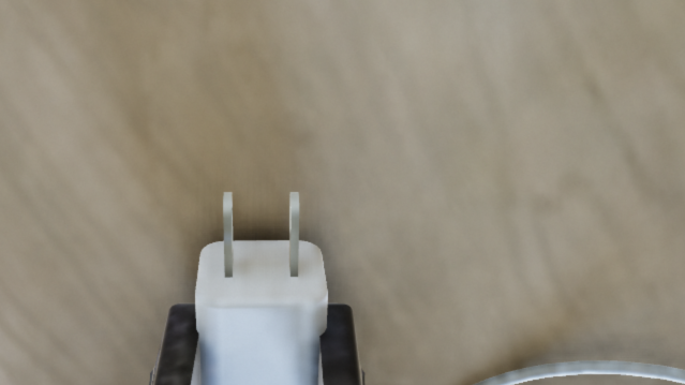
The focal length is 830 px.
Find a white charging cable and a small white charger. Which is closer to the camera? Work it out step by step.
White charging cable: at (503, 380), depth ≈ 18.9 cm
Small white charger: at (256, 348), depth ≈ 15.4 cm
Depths: 15.4 < 18.9
Closer: small white charger
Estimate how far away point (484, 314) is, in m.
0.19
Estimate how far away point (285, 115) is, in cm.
16.8
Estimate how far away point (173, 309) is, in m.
0.16
